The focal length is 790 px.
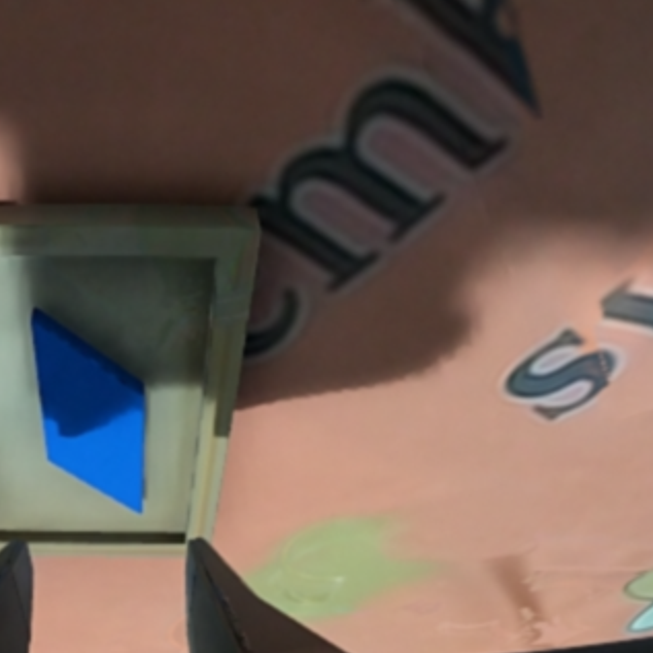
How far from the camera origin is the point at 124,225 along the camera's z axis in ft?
0.425

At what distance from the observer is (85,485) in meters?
0.181

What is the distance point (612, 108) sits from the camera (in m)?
0.138

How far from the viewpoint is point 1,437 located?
0.165 metres

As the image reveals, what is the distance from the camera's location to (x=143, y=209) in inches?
5.27

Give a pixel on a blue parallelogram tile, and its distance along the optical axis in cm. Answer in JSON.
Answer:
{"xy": [110, 433], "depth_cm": 16.3}

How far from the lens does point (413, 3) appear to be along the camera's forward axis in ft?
0.389

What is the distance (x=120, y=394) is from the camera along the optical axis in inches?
6.13

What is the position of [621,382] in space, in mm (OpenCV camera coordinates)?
(74, 12, 189)

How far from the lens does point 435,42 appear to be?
123 mm
